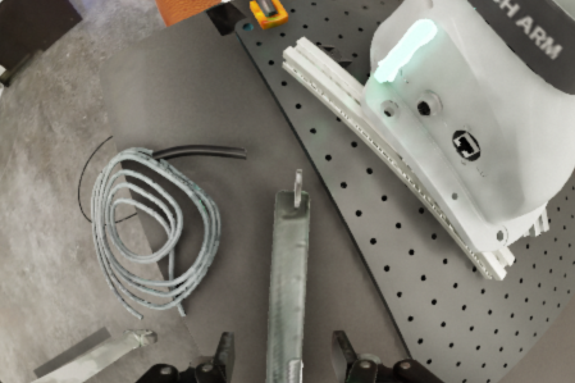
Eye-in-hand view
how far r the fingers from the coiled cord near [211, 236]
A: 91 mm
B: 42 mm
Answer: A
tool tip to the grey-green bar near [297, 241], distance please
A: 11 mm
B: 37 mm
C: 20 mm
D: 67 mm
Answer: D
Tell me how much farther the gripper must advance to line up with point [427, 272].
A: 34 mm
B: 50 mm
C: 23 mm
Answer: B
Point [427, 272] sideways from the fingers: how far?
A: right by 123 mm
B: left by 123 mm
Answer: A
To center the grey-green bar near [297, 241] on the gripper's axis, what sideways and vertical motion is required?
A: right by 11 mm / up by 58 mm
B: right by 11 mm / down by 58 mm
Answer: A
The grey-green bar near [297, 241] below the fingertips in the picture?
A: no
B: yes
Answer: A
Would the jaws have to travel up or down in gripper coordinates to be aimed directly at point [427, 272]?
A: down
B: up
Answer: B
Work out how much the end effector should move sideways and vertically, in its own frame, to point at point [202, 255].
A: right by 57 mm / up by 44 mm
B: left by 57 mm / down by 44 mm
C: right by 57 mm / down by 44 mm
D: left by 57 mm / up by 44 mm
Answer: D
